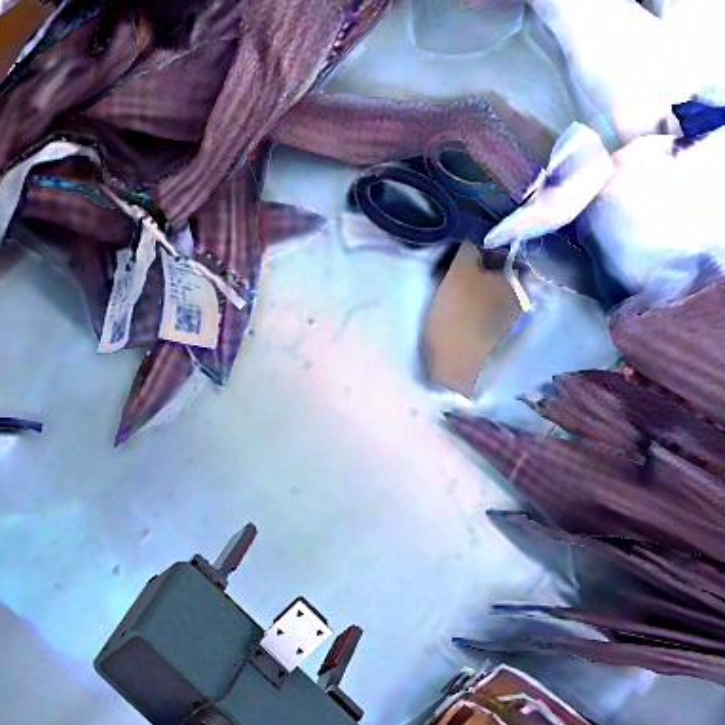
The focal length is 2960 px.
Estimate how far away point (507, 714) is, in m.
1.841
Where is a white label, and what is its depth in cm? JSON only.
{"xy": [200, 304], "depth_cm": 191.5}
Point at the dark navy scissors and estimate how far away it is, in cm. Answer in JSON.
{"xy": [469, 230], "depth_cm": 195.4}
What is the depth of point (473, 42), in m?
1.993
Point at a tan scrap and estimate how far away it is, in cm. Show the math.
Position in the image: (477, 323)
Edges: (436, 383), (495, 269)
Apparent size = sqrt((495 - 436)^2 + (383 - 269)^2) = 128 px
Actual size ≈ 8.5 cm
Depth = focal length * actual size / apparent size = 2960 * 8.5 / 128 = 196.6 cm
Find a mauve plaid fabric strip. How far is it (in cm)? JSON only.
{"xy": [65, 67], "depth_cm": 191.3}
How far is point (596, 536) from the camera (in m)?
1.905
